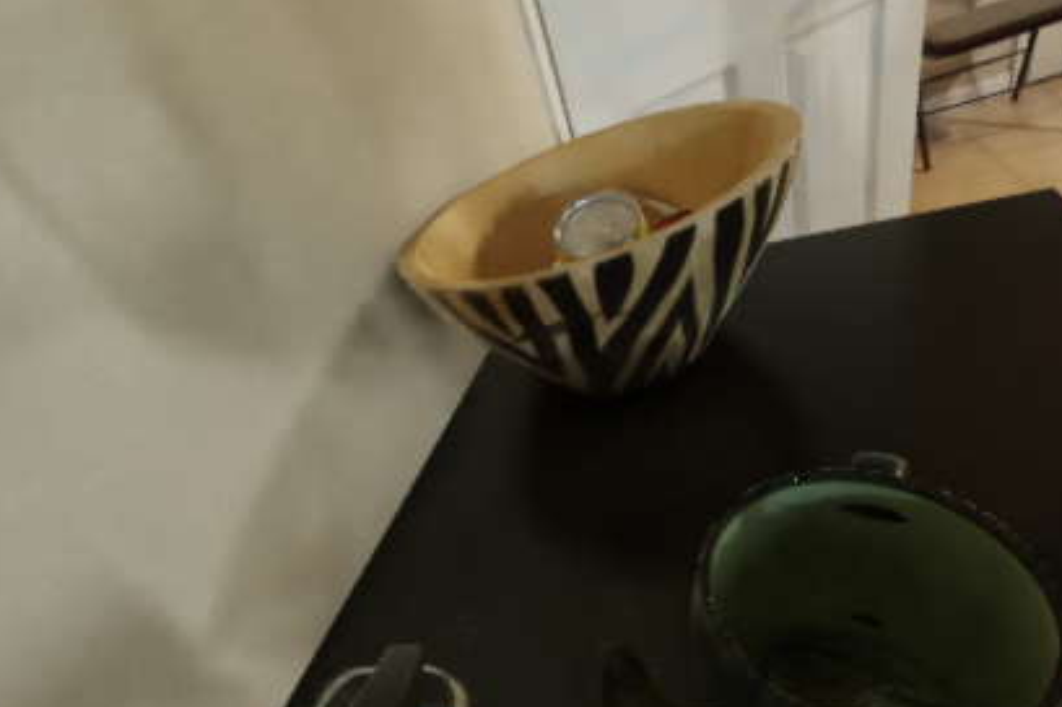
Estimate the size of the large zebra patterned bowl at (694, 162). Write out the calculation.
True span ≈ 22.7 cm
Edge pixels: (466, 335), (794, 171)
Span in the image = √((794 - 466)² + (335 - 171)²) = 367 px
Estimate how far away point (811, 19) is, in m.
0.95
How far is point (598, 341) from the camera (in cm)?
34.1
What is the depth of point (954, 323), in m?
0.36
